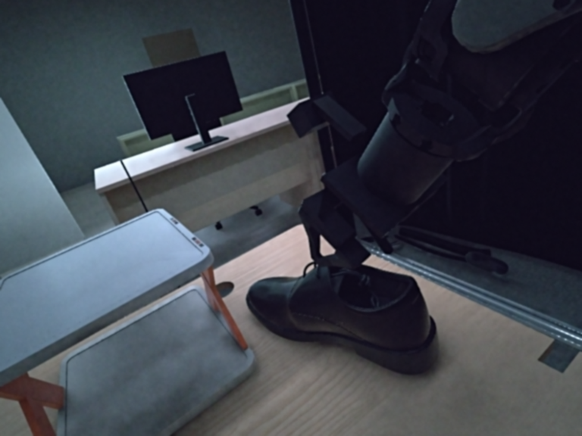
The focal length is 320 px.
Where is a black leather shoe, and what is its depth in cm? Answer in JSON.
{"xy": [373, 297], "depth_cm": 39.0}
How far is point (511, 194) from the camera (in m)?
1.361
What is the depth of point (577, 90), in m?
1.069
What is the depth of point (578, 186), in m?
1.183
